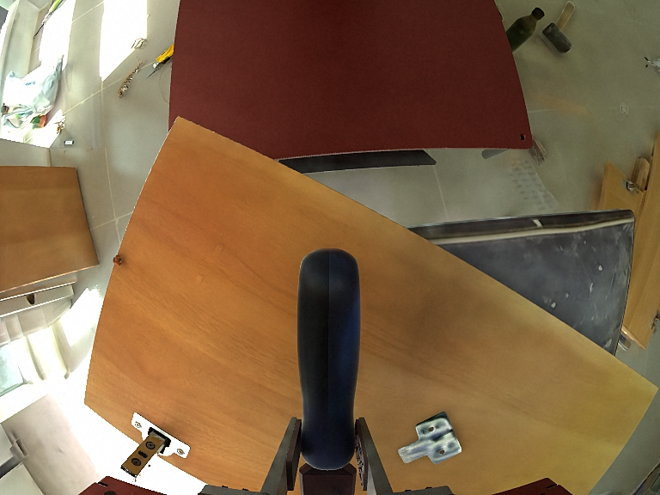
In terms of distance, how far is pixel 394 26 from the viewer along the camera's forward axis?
0.400 m

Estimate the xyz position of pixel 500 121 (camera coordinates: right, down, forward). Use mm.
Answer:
(261, -192, 408)

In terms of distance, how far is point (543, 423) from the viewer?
0.745 feet

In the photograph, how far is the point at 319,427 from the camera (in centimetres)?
14.9

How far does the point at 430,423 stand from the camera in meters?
0.223

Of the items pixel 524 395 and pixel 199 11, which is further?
pixel 199 11

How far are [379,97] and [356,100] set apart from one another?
0.034 meters

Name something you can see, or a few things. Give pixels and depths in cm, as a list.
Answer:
- chisel (332, 369): 14.1 cm
- wooden handled hammer (553, 32): 60.2 cm
- hinge mounting plate (444, 436): 22.1 cm
- white plastic bag (35, 94): 59.1 cm
- green bottle (515, 34): 56.8 cm

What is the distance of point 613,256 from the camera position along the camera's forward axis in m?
0.235

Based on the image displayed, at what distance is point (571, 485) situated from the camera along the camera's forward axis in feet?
0.770

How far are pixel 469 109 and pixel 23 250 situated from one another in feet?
3.050

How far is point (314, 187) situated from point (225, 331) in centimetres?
12.4

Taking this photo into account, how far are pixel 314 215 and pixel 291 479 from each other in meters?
0.164

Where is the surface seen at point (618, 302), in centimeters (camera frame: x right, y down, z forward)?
(31.8, 6.0, 24.2)

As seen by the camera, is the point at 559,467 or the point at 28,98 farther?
the point at 28,98

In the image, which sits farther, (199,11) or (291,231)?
(199,11)

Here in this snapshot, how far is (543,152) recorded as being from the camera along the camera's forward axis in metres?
0.663

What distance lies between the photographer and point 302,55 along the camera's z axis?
40.5 cm
